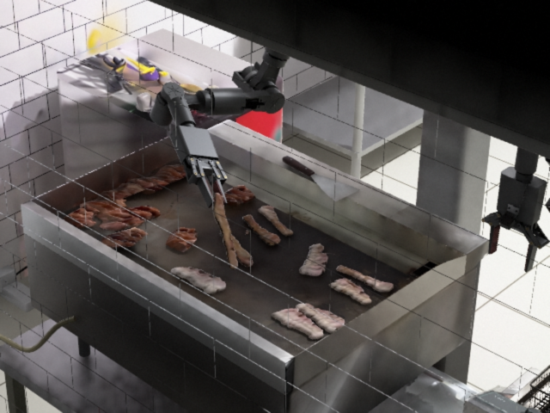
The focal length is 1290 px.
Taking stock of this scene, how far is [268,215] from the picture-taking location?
3.236 metres

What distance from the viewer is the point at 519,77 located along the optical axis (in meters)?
1.867

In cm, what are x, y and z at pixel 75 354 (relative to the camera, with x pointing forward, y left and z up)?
(334.4, 52.0, -38.6)

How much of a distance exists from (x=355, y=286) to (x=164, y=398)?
590 mm

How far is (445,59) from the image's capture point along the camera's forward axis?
1949mm

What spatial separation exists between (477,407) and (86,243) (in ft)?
3.535

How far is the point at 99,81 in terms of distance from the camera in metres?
4.258

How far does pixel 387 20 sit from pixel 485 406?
763 millimetres

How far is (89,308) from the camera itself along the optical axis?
308.9 cm

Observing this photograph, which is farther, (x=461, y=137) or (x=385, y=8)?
(x=461, y=137)

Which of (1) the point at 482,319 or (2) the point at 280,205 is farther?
(1) the point at 482,319

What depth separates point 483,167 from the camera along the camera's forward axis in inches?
135.11

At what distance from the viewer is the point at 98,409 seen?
3159 mm

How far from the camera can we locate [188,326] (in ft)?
9.238

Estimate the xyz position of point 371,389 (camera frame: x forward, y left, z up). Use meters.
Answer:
(2.925, -0.220, -0.416)

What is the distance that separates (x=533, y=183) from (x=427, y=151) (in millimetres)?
703

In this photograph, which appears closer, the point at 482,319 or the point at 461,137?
the point at 461,137
